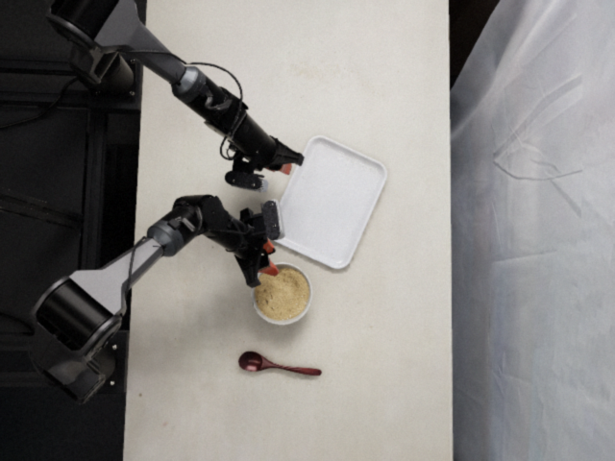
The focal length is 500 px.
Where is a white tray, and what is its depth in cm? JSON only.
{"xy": [322, 192], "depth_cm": 110.4}
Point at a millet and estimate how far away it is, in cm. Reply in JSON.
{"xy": [258, 290], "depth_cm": 102.7}
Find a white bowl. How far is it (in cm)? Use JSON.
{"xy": [289, 266], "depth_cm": 103.4}
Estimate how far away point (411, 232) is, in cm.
111.4
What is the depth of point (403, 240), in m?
1.111
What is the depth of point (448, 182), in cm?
113.2
